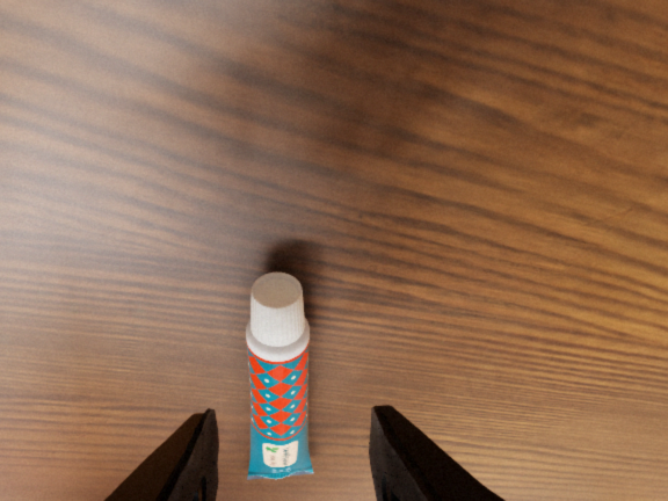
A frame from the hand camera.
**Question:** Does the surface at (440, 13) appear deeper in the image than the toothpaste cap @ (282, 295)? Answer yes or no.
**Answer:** No.

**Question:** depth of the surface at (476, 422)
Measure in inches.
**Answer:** 8.6 inches.

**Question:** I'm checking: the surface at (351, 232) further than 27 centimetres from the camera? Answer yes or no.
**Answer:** No.

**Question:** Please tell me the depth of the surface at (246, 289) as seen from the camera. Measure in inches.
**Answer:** 5.4 inches.

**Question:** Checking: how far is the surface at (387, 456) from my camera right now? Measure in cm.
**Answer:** 7.1 centimetres.

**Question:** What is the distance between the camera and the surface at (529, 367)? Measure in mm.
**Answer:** 189 millimetres.

